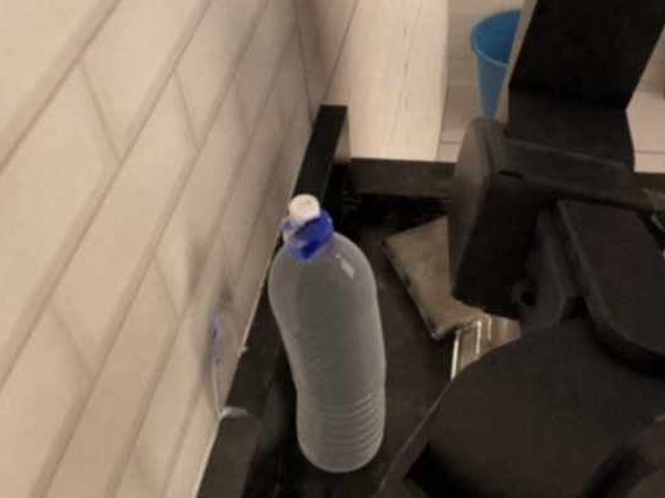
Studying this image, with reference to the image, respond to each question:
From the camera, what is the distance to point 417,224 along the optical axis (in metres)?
0.738

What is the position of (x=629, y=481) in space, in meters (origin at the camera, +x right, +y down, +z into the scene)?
(0.093, 0.073, 0.254)

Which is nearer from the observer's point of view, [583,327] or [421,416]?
[583,327]

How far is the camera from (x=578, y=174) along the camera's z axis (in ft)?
1.489

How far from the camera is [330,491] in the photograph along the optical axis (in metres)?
0.568

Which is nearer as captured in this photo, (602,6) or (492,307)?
(492,307)

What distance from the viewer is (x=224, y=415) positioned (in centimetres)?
51.2

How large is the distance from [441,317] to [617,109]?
0.671 feet

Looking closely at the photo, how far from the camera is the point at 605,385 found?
0.928 ft

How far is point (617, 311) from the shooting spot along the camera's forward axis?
31.1cm

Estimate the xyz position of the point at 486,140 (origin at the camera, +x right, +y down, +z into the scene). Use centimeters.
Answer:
(9.6, -6.8, 49.3)

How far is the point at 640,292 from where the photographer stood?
0.329 m

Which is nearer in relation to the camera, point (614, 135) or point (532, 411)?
point (532, 411)

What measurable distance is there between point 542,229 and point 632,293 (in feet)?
0.301

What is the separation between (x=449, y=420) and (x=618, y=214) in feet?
0.603

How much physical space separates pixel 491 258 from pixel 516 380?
17.5 centimetres

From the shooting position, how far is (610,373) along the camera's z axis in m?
0.291

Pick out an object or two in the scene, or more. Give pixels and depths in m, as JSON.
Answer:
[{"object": "clear plastic bottle", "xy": [342, 410], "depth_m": 0.514}]
